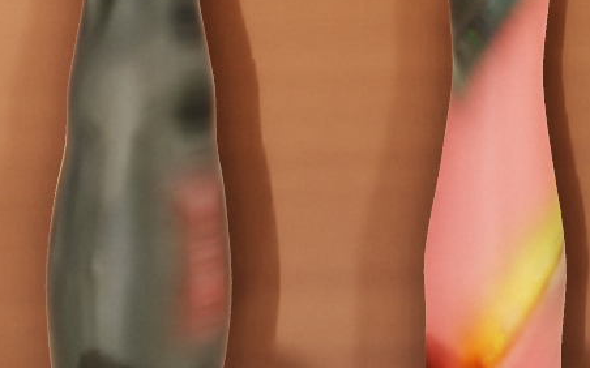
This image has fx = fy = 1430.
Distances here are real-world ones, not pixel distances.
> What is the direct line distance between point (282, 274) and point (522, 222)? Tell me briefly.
Around 0.037 metres.
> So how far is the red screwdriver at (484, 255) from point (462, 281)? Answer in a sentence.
My estimate is 0.005 metres.
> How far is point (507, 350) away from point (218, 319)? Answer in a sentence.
I'd say 0.038 metres.
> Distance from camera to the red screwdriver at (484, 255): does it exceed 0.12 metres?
yes
